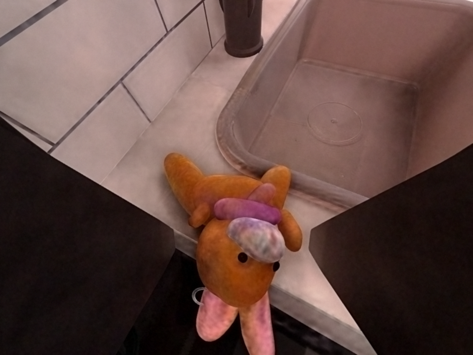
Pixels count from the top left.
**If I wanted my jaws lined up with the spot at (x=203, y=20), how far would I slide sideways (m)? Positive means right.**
-0.030

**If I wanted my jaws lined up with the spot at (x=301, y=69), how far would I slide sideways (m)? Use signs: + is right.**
0.085

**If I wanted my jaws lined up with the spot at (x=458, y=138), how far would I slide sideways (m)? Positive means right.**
0.166

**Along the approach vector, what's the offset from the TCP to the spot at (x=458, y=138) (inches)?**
2.4

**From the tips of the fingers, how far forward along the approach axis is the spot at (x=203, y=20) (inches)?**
4.0

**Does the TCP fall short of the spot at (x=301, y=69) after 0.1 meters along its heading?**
Yes.

